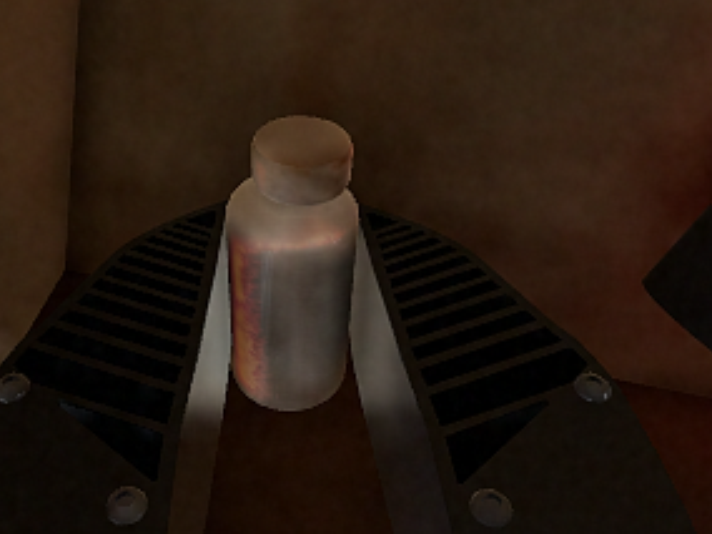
(1) Estimate the real-world distance between the white vial near (292, 302) and the surface at (625, 96).
Solution: 8.5cm
(2) farther from camera: the surface at (625, 96) or the surface at (251, 352)?
Solution: the surface at (625, 96)
(3) How far back from the lens is the surface at (462, 522)?
Solution: 7.5cm
(4) Depth reading at the surface at (439, 46)?
Solution: 14.6cm
